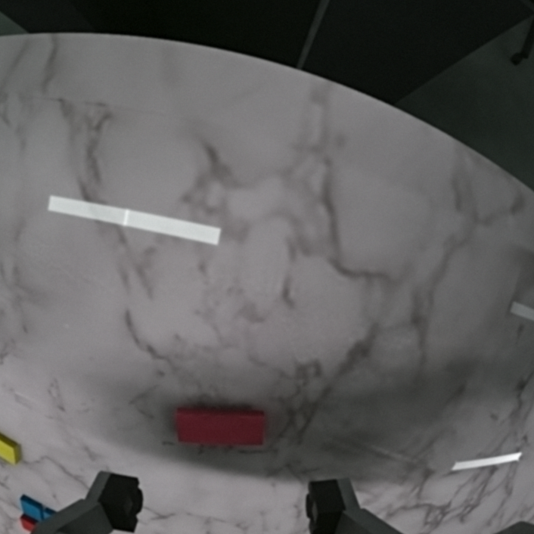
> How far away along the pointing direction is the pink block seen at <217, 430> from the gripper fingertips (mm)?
44 millimeters
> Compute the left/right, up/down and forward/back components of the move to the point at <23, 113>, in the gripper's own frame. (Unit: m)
0.104 meters to the left, 0.154 meters up, 0.052 meters forward
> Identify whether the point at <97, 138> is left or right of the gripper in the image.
left
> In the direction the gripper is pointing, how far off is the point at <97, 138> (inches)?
2.0 inches
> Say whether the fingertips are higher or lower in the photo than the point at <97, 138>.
lower
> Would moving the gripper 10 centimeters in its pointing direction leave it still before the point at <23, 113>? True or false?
false
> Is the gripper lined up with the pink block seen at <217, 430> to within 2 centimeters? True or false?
true
